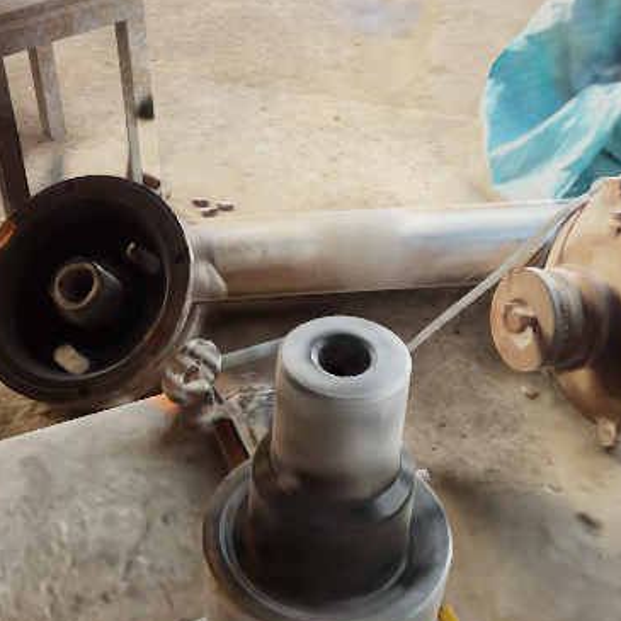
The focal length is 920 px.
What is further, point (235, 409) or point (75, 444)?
point (235, 409)

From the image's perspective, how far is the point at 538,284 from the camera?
2.956 feet

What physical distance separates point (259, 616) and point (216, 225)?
101.8cm

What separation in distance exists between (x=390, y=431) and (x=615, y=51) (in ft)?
4.558

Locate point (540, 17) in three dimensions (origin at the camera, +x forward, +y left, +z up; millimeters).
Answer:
(1376, -329, 417)

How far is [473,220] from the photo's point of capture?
45.45 inches

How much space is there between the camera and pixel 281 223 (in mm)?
1131

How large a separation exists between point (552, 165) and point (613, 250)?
0.389 meters

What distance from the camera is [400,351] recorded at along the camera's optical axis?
0.114m

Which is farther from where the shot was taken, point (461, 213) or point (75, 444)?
point (461, 213)

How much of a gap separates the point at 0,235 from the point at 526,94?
0.762 m

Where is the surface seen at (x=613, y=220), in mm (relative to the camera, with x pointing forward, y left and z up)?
(932, -300, 87)

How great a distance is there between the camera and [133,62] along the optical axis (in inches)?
47.28

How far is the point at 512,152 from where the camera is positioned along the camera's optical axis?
1338 mm

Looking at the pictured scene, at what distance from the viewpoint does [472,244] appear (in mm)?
1146

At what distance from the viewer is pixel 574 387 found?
995 mm
